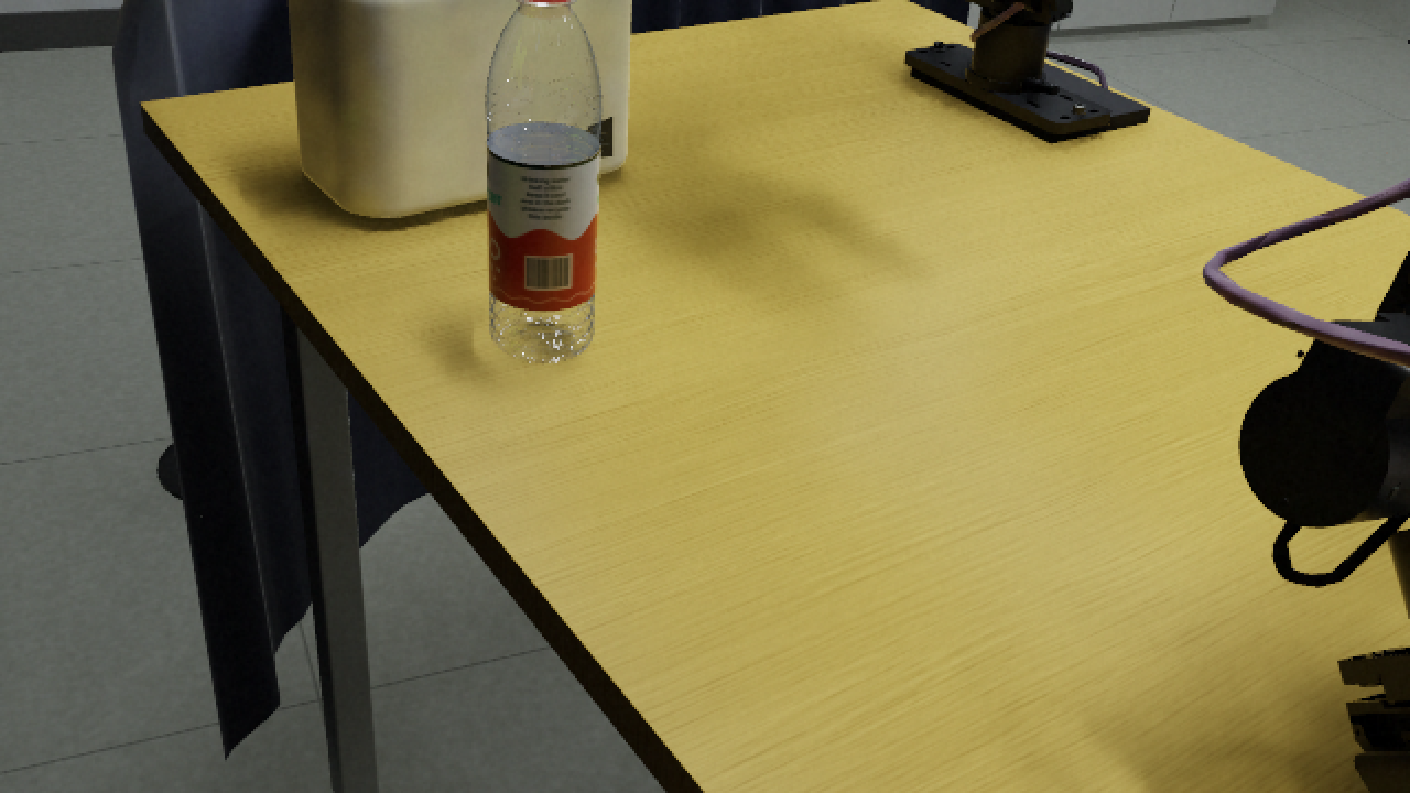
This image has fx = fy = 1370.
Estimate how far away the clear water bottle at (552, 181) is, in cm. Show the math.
Real size ≈ 6.0 cm
Opposite edges: (487, 181), (598, 181)
Apparent size = 598 - 487 = 111 px
Distance = focal length × real size / apparent size = 1370 × 6.0 / 111 = 74.1 cm
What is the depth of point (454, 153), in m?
0.923
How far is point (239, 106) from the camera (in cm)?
109.2
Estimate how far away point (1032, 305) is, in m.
0.901
